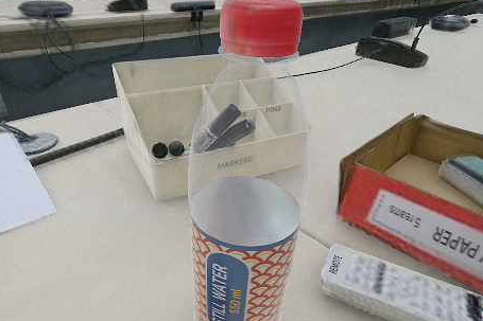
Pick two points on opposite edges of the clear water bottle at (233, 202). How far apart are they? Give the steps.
True span ≈ 5.8 cm
Edges: (189, 199), (304, 207)
Apparent span = √((304 - 189)² + (207 - 199)²) = 115 px
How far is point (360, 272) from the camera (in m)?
0.275
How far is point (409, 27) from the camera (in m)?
1.363
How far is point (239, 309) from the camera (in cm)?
18.7
